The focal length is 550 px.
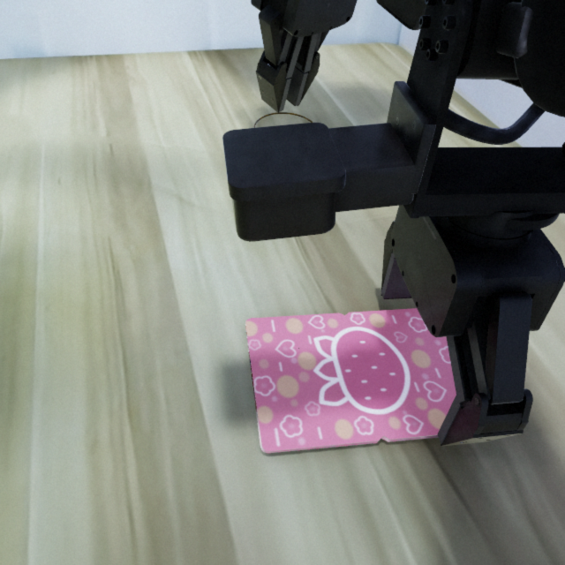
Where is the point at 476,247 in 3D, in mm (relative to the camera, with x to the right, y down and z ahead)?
(89, -16, 253)

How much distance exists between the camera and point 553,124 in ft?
1.741

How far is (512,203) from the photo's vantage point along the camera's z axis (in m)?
0.239

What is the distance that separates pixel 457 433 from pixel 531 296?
0.256 feet

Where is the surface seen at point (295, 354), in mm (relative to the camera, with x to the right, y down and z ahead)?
(8, 45, 345)

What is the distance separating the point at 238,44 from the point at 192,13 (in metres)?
0.073

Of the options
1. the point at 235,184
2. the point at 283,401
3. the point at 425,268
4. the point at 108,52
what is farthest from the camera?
the point at 108,52

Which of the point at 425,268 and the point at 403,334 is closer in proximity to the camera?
the point at 425,268

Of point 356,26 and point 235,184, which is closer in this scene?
point 235,184

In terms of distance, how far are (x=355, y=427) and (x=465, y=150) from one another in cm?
15.9

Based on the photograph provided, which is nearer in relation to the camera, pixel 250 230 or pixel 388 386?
pixel 250 230

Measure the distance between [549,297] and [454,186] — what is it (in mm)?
74

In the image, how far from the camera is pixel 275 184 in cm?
21.1

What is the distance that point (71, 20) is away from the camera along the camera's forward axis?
2.163 feet

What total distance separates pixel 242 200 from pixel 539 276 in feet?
0.457

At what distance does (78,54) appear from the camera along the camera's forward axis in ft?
2.247

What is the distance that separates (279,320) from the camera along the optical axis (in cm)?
36.6

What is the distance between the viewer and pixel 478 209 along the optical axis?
0.238 meters

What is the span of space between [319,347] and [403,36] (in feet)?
1.946

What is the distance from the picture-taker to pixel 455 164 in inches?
9.79

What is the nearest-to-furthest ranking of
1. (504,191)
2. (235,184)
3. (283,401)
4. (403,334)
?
(235,184) < (504,191) < (283,401) < (403,334)

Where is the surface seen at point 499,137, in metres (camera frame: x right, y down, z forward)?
(0.092, -0.062, 0.233)

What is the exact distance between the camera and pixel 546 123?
540 millimetres
